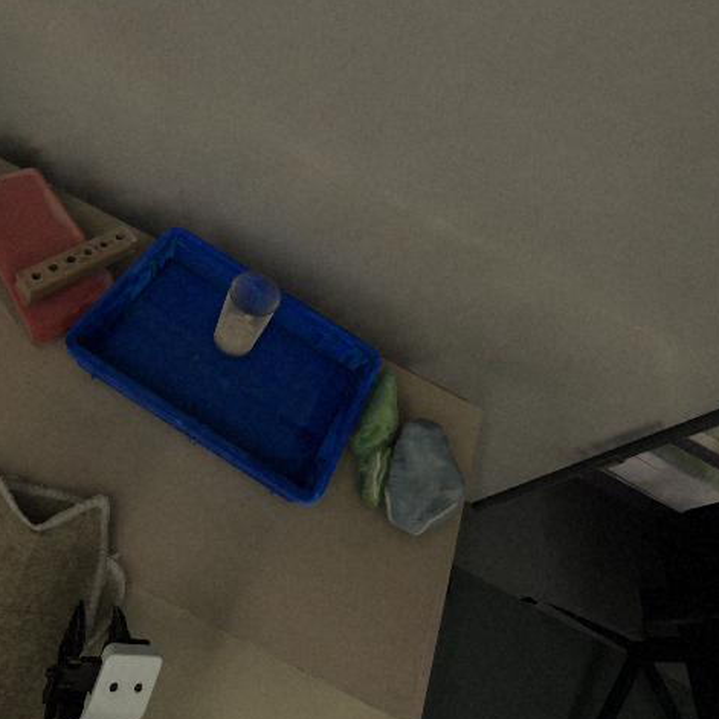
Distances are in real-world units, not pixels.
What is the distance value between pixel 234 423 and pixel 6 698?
339mm

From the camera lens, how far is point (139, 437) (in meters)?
0.694

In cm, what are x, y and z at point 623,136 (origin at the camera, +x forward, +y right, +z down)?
(61.5, 29.1, -26.4)

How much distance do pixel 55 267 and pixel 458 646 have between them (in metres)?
1.367

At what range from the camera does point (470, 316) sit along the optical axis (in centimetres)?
94.8

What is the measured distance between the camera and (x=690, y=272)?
767mm

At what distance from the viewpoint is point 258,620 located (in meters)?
0.680

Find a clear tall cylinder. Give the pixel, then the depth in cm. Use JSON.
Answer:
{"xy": [258, 307], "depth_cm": 76.2}

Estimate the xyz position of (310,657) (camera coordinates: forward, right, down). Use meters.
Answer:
(0.690, -0.065, 0.308)

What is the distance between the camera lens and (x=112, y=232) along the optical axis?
70.4cm

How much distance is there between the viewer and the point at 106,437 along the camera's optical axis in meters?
0.678

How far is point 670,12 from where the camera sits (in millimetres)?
496

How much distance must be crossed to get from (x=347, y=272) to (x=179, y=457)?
0.399 m

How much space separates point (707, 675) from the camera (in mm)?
1269

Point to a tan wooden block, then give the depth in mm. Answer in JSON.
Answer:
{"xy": [38, 281], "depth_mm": 638}

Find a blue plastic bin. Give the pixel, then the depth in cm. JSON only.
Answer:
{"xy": [151, 310], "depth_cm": 75.9}
